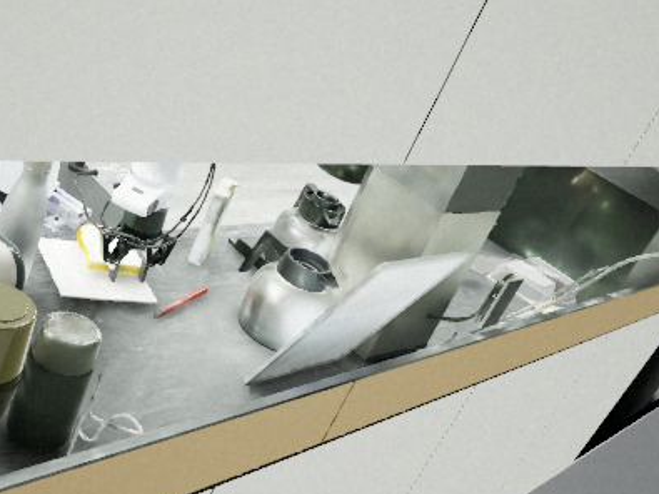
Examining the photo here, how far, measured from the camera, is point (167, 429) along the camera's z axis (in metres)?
1.094

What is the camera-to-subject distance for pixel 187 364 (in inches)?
56.24

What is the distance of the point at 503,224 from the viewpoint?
2.665 metres

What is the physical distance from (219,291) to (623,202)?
4.233ft

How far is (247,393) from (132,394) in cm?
21.5

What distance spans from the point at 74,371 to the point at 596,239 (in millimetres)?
1805

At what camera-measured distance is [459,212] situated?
5.272 ft

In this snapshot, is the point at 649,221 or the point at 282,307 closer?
the point at 282,307

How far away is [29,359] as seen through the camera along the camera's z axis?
1067mm

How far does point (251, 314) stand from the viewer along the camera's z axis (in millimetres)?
1584

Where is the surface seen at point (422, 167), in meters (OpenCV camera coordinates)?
(0.167, -0.142, 1.582)

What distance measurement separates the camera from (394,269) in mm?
1294

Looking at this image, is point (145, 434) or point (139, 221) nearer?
point (145, 434)

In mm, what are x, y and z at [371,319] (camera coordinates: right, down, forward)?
(72, 127, 1508)

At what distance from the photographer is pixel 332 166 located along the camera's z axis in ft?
5.795

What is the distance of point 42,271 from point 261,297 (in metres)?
0.392

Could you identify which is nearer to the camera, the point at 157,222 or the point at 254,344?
the point at 157,222
